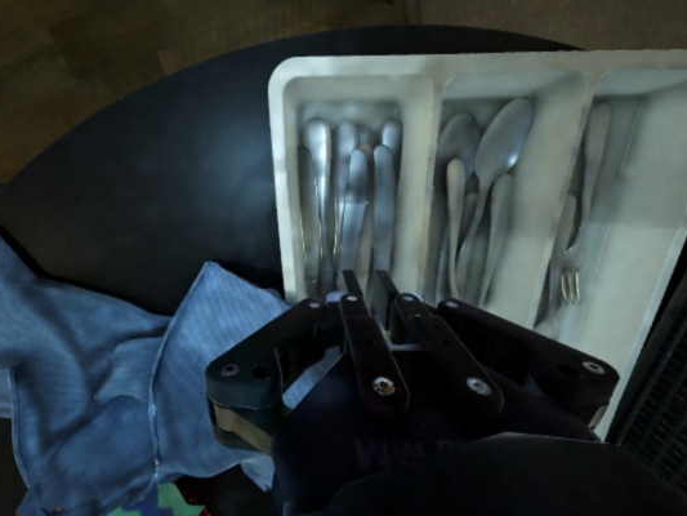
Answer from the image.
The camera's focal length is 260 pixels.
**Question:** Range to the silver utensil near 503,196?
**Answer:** roughly 223 mm

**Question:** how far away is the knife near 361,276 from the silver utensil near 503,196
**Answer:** roughly 129 mm

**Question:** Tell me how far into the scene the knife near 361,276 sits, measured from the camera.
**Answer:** roughly 227 mm

